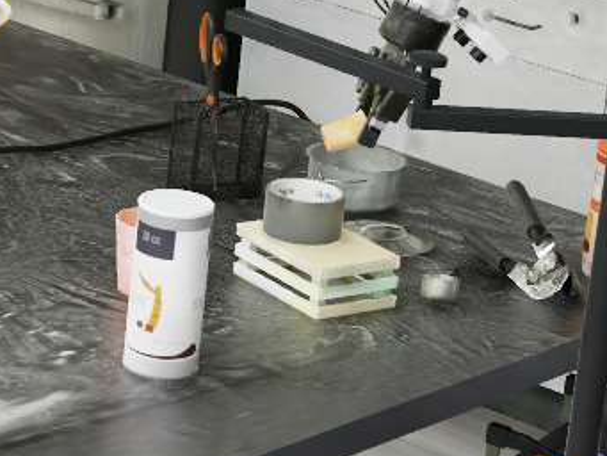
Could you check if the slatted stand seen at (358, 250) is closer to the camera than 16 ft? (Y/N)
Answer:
Y
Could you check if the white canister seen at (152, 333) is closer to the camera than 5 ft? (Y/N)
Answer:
N
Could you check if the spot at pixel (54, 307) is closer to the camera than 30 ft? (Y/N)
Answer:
Y
